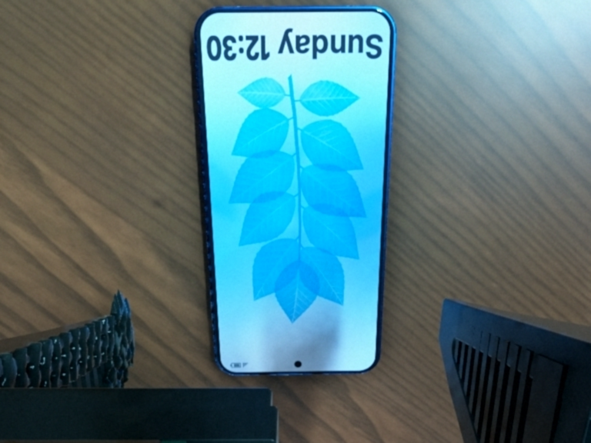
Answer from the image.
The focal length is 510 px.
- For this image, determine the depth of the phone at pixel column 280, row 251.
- ~21.6 cm.
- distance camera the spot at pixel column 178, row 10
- ~19.6 cm.
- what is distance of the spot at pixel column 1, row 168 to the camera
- ~21.7 cm.
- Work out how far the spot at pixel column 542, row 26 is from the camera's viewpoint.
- ~19.5 cm.
